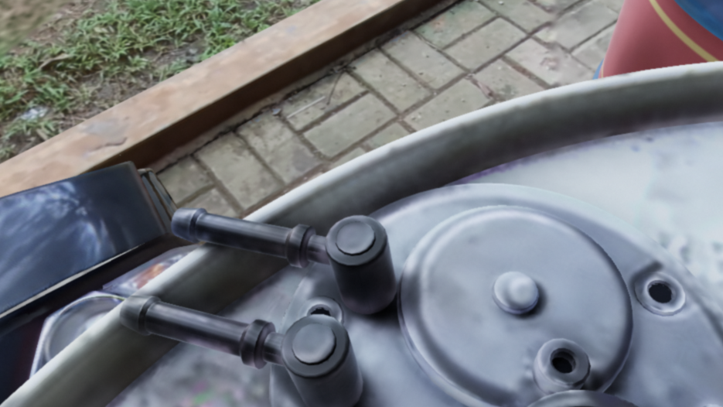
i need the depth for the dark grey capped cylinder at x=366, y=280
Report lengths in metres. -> 0.15
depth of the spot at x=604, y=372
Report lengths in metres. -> 0.15
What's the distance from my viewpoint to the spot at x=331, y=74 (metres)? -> 1.49
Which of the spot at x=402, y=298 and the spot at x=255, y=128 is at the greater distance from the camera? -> spot at x=255, y=128
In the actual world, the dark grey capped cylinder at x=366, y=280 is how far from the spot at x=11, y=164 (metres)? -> 1.26
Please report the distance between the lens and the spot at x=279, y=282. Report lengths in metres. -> 0.18
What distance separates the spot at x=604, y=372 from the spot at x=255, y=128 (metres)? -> 1.29
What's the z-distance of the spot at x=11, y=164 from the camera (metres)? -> 1.21
